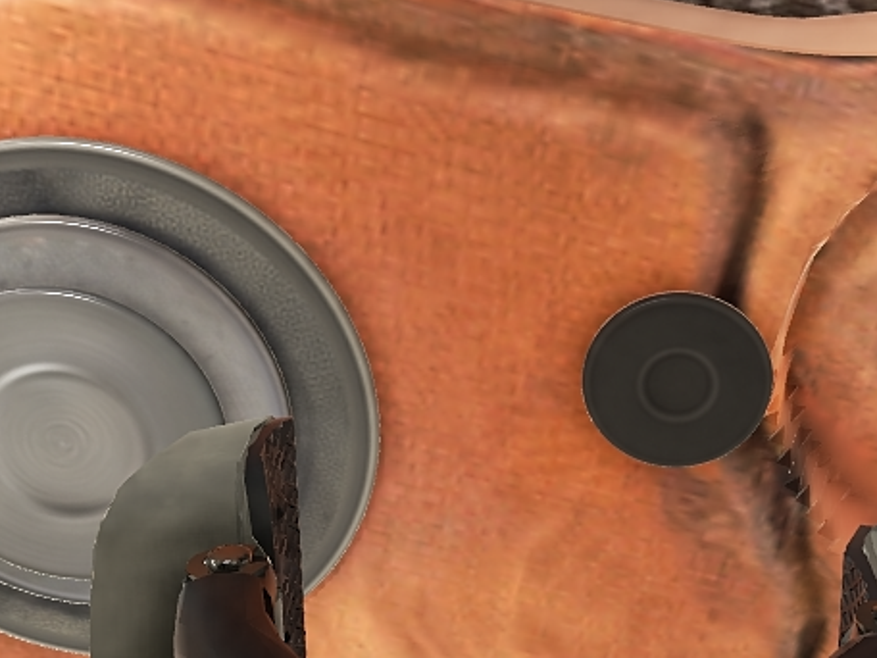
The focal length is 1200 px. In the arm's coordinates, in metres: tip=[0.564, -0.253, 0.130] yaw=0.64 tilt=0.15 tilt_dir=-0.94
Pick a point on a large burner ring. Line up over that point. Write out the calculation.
Large burner ring: at (95, 176)
Where the gripper would land: (585, 328)
Error right in the picture ~ -0.107 m
Error up in the picture ~ 0.037 m
Picture right, in the arm's axes = (cos(yaw), sin(yaw)) = (cos(0.64), sin(0.64)) = (0.802, 0.597)
Picture up, in the arm's axes = (-sin(yaw), cos(yaw)) = (-0.597, 0.802)
Move = error right * picture right + error up * picture up = -0.107 * (0.802, 0.597) + 0.037 * (-0.597, 0.802) = (-0.108, -0.034) m
Target = tip + move = (0.564, -0.253) + (-0.108, -0.034) = (0.456, -0.287) m
Distance to move = sqrt((-0.108)**2 + (-0.034)**2) = 0.113 m
Already lined up (within 0.02 m)? 0.113 >= 0.02, so no
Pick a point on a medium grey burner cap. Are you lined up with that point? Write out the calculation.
Medium grey burner cap: at (133, 268)
Where the gripper would land: (585, 328)
Error right in the picture ~ -0.099 m
Error up in the picture ~ 0.018 m
Picture right, in the arm's axes = (cos(yaw), sin(yaw)) = (cos(0.64), sin(0.64)) = (0.802, 0.597)
Picture up, in the arm's axes = (-sin(yaw), cos(yaw)) = (-0.597, 0.802)
Move = error right * picture right + error up * picture up = -0.099 * (0.802, 0.597) + 0.018 * (-0.597, 0.802) = (-0.090, -0.045) m
Target = tip + move = (0.564, -0.253) + (-0.090, -0.045) = (0.474, -0.298) m
Distance to move = sqrt((-0.090)**2 + (-0.045)**2) = 0.101 m
Lined up (within 0.02 m)? 0.101 >= 0.02, so no
